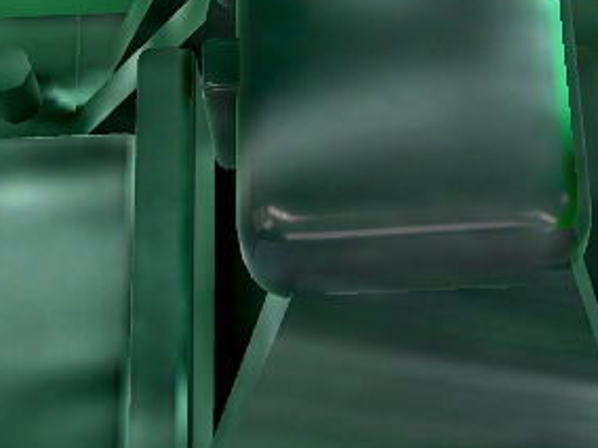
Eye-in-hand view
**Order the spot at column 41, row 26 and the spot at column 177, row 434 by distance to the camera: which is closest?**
the spot at column 177, row 434

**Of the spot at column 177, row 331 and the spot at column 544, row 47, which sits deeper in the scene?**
the spot at column 177, row 331

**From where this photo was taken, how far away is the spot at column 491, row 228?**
74 mm

